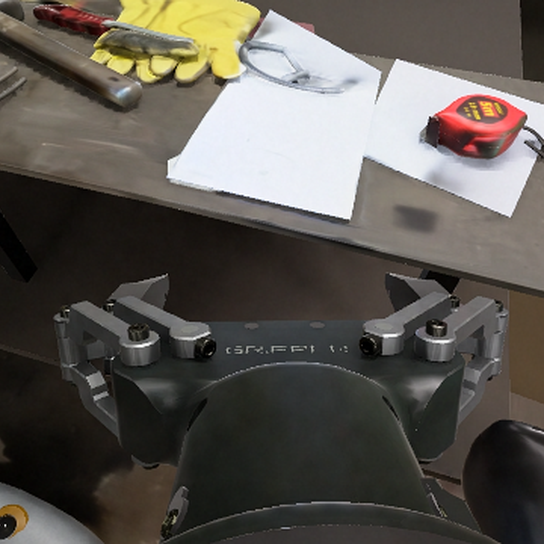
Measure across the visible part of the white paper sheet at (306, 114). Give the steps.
True span ~ 18.4 cm
Endpoints: (219, 94), (368, 129)
Apparent span = sqrt((368 - 219)**2 + (129 - 94)**2) = 153 px
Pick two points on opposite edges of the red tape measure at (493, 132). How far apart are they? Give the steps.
True span ~ 6.8 cm
Endpoints: (490, 158), (498, 96)
Apparent span = sqrt((498 - 490)**2 + (158 - 96)**2) = 63 px
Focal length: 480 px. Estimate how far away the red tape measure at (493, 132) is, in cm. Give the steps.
Distance from the camera = focal length * true span / apparent span = 480 * 6.8 / 63 = 51.8 cm
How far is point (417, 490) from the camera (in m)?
0.072
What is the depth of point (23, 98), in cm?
57.5
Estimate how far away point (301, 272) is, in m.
1.239
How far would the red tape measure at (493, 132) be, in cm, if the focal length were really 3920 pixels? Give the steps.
Distance from the camera = focal length * true span / apparent span = 3920 * 6.8 / 63 = 423.1 cm
